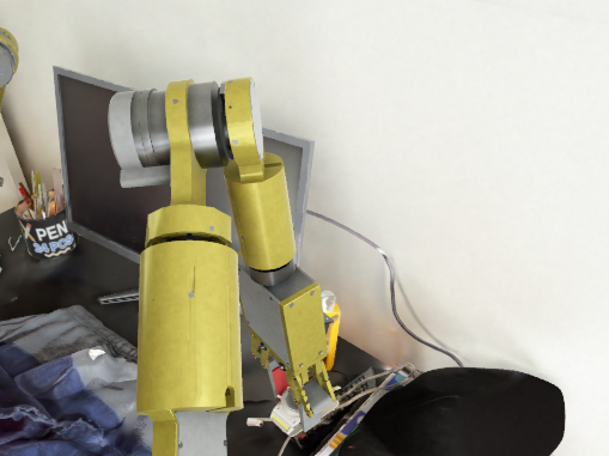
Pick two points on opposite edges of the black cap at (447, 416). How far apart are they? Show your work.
Physical size ≈ 22.3 cm
Endpoints: (369, 408), (564, 429)
Apparent size = √((564 − 369)² + (429 − 408)²) = 196 px
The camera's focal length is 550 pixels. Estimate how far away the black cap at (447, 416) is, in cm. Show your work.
Depth = focal length × physical size / apparent size = 550 × 22.3 / 196 = 62.6 cm
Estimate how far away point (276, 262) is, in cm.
46.8
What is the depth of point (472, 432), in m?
0.63
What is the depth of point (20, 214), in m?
1.11
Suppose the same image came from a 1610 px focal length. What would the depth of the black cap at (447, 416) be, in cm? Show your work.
Depth = focal length × physical size / apparent size = 1610 × 22.3 / 196 = 183.2 cm
